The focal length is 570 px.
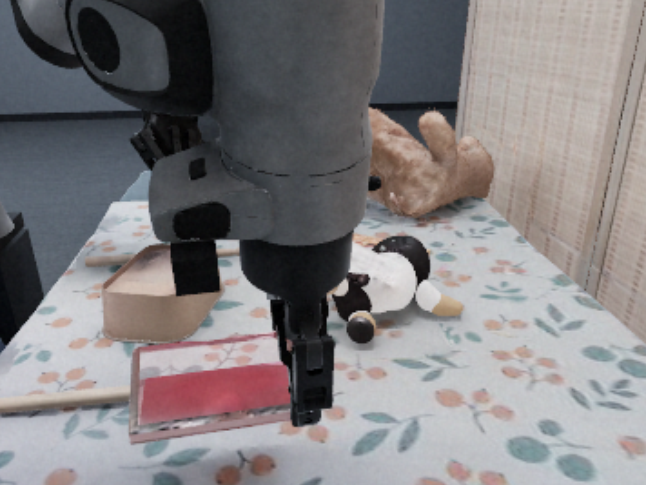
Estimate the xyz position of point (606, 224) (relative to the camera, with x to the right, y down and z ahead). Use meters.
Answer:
(0.475, -0.029, 0.948)

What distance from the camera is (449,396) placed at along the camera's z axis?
569 millimetres

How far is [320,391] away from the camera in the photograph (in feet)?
1.25

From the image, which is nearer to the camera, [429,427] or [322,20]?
[322,20]

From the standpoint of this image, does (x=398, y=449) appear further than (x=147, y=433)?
Yes

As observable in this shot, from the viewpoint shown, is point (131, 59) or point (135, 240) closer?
point (131, 59)

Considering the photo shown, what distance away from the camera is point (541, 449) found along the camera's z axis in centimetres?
49.8

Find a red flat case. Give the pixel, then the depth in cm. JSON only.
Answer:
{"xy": [254, 373], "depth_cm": 44.9}

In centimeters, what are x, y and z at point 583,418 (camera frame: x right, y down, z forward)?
(24.9, 16.8, 53.5)

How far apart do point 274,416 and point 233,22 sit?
275 millimetres

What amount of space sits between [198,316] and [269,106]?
0.47 metres

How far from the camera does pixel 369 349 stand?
65.2cm

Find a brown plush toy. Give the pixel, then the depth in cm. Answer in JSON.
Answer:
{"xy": [421, 182], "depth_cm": 100.3}

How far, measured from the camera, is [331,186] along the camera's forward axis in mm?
312

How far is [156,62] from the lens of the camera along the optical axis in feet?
0.95

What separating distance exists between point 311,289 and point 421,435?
0.24m

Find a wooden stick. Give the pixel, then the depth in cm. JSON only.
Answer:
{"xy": [55, 398], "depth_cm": 55.7}

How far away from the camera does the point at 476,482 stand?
18.30 inches

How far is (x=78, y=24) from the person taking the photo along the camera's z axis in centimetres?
30.8

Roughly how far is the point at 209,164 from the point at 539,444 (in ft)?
1.26
